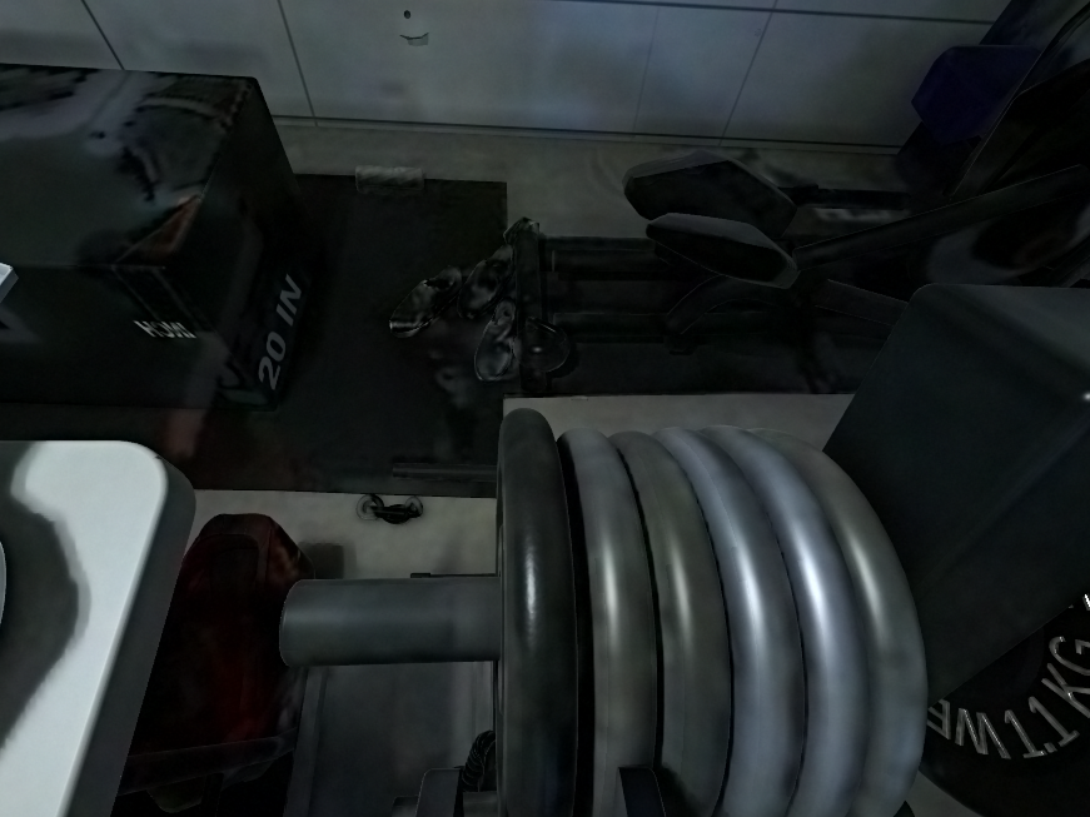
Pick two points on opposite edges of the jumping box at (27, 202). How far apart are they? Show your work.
Physical size ≈ 79.1 cm
Opposite edges: (16, 402), (35, 65)
Size in pixels = √((35 - 16)² + (402 - 65)²) = 338 px
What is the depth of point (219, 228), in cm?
105.9
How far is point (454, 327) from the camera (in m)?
1.514
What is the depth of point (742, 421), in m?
1.437
